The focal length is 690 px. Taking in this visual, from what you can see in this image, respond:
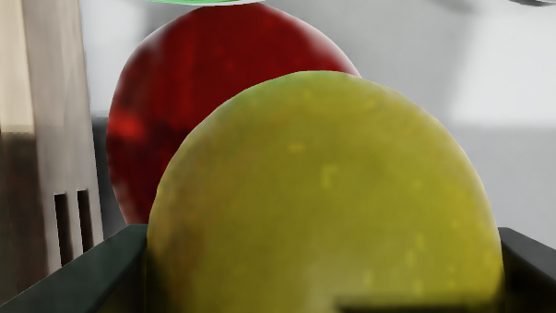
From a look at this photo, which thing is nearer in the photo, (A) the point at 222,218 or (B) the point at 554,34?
(A) the point at 222,218

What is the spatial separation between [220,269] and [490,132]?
166mm

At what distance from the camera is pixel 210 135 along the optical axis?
92 millimetres

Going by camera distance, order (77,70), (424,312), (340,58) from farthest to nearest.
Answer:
(77,70), (340,58), (424,312)

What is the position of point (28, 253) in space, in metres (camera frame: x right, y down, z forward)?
(-0.064, 0.025, 0.177)

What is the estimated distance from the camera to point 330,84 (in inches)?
3.67

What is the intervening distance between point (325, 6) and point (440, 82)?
4.5 centimetres

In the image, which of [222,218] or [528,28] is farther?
[528,28]

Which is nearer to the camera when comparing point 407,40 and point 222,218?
point 222,218

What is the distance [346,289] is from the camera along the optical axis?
79mm

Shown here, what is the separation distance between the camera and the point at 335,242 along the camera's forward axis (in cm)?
7.9

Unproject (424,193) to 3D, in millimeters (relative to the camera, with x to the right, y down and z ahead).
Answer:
(18, 4, 83)

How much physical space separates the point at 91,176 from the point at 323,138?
15.4cm

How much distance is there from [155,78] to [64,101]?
0.050 meters

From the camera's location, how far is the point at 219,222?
8.4cm

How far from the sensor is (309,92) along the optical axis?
0.091 meters

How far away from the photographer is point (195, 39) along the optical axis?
0.167 meters

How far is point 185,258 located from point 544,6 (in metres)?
0.184

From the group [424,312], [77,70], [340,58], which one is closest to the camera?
[424,312]

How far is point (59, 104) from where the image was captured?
19.9 centimetres

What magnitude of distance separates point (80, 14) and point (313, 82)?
158 mm

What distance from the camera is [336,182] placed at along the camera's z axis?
82 mm

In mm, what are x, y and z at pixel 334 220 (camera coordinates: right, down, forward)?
(7, 7, 80)
